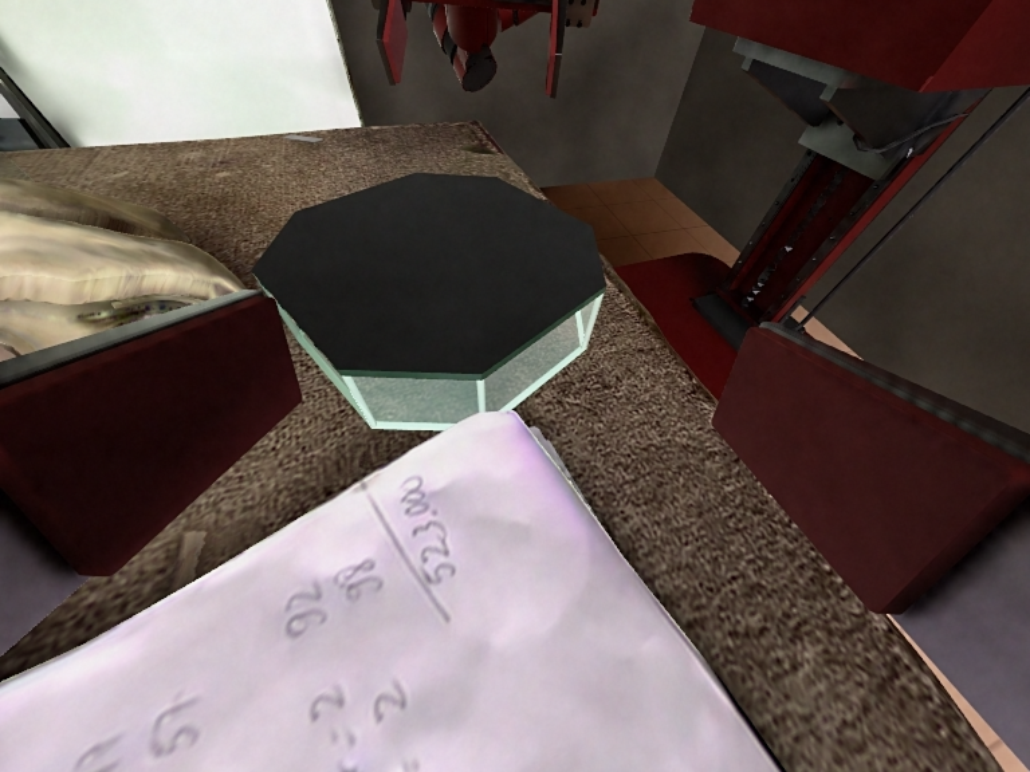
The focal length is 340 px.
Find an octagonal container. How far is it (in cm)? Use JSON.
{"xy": [389, 283], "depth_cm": 14.0}
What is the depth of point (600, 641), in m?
0.10
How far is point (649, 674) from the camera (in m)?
0.10
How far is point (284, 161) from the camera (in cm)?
29.0
